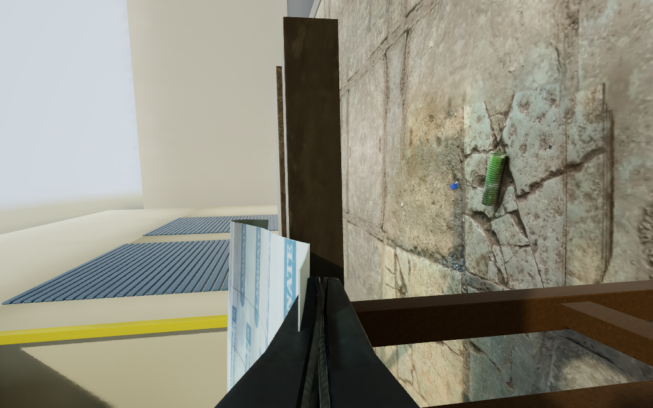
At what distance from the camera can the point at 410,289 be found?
1.32 m

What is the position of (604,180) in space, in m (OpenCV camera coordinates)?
(0.432, -0.037, 0.569)

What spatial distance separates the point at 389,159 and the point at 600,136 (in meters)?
0.93

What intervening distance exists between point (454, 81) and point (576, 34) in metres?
0.39

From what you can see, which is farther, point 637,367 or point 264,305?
point 637,367

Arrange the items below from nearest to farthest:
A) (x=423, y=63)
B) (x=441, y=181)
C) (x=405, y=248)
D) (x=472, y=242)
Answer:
1. (x=472, y=242)
2. (x=441, y=181)
3. (x=423, y=63)
4. (x=405, y=248)

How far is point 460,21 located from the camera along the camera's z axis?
952 millimetres

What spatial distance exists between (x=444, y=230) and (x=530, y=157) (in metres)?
0.39

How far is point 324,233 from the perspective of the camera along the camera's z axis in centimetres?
14.9

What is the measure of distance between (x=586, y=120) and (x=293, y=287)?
26.14 inches

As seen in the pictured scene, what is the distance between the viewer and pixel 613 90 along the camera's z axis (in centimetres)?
54.8

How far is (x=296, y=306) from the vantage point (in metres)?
0.08

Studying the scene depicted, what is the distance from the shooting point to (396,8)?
4.491ft

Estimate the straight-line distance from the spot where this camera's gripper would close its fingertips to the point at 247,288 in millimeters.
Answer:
168

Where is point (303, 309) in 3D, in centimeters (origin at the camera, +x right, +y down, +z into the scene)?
(-0.5, 2.2, 7.7)

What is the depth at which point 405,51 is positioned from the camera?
51.26 inches

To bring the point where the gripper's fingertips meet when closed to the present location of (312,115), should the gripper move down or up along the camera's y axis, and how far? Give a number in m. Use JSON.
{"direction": "up", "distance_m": 0.061}

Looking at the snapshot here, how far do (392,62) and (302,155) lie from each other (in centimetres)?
141.2

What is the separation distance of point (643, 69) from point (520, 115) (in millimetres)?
248

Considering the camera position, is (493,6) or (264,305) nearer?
(264,305)

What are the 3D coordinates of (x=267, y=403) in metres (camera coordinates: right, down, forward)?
(-0.008, 0.027, 0.050)

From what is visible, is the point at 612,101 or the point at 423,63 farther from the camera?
the point at 423,63

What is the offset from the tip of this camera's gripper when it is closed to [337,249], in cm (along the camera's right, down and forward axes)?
(0.6, -0.6, 5.4)

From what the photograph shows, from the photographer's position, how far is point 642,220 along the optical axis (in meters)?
0.51

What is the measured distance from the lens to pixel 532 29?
0.70 metres

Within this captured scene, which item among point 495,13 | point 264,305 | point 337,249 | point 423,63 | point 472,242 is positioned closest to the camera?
point 337,249

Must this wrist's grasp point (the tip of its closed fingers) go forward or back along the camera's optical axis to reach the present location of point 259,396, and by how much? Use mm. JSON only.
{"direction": "back", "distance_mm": 45}
